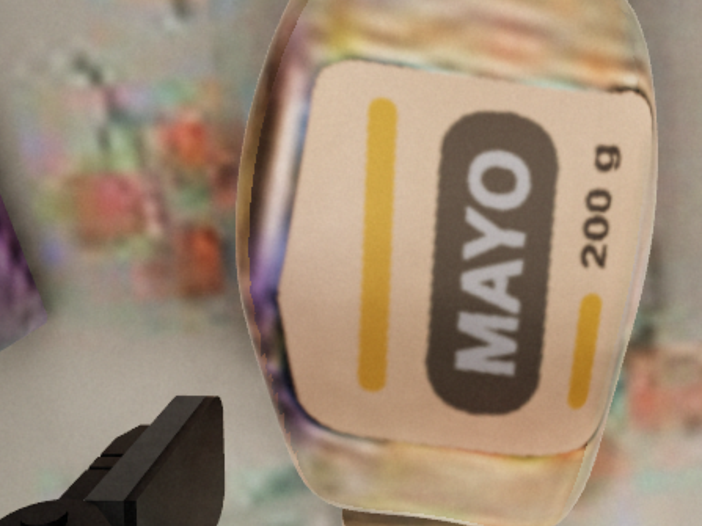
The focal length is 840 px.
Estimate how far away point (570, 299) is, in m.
0.150
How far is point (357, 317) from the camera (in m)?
0.150
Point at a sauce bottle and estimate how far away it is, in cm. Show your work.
Pixel: (407, 377)
Opposite edges: (235, 228), (653, 228)
Size in the image = 653 - 235 = 418 px
True size ~ 7.8 cm
Distance = focal length * true size / size in the image = 840 * 7.8 / 418 = 15.7 cm
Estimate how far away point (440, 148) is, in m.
0.147
